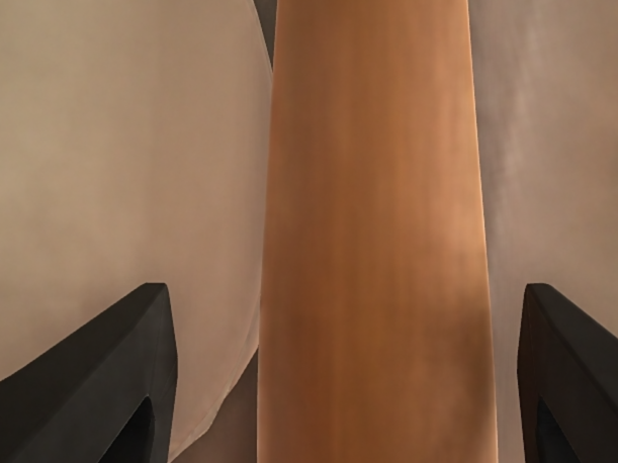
How much distance separates the camera from the spot at (26, 160)?
[1] 24.3 centimetres [2] 46.6 centimetres [3] 12.7 centimetres

[3]

Work out how far the spot at (437, 173) is from the camera's viewpoint.
[1] 11.2 centimetres [2] 7.3 centimetres

[1]

I want to know how far the spot at (196, 122) is from the camera.
[1] 9.1 centimetres [2] 12.9 centimetres [3] 18.3 centimetres

[2]

How far does the spot at (461, 134) lie from the point of view of this shot?
[1] 11.4 centimetres [2] 6.3 centimetres

[1]

camera to the spot at (535, 413) distance pls
[1] 11.4 centimetres [2] 7.2 centimetres [3] 4.5 centimetres [4] 18.0 centimetres

[1]

From this vantage point, how far off is the spot at (27, 350)?
[1] 26.0 centimetres [2] 50.7 centimetres [3] 13.4 centimetres [4] 6.9 centimetres

[3]

How much is the distance from the spot at (437, 173) to the spot at (461, 134)?

0.6 centimetres

